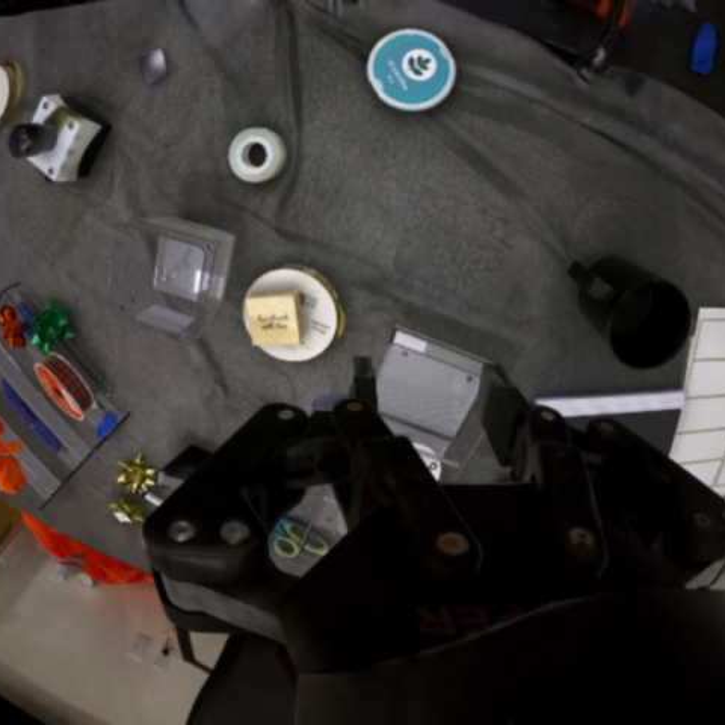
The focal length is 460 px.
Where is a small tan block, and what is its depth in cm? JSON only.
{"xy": [265, 320], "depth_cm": 44.1}
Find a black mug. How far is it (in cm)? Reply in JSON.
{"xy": [606, 292], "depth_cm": 33.1}
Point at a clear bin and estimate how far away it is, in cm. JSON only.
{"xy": [148, 280], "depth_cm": 45.4}
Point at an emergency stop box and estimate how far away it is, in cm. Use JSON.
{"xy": [53, 127], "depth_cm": 36.8}
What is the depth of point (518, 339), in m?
0.455
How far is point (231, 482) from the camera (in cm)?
9.0
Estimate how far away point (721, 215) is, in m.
0.352
